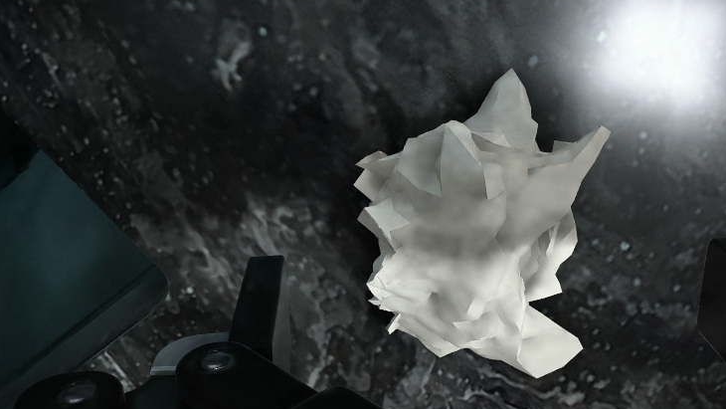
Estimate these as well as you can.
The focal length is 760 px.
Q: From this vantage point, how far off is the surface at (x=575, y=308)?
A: It's 22.2cm away.
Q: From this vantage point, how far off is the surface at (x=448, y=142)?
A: It's 15.9cm away.
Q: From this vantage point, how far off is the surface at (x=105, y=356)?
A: It's 22.2cm away.
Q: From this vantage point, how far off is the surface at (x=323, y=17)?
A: It's 19.0cm away.
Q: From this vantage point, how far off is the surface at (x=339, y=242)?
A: It's 21.2cm away.
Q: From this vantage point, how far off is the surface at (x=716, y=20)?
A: It's 19.4cm away.
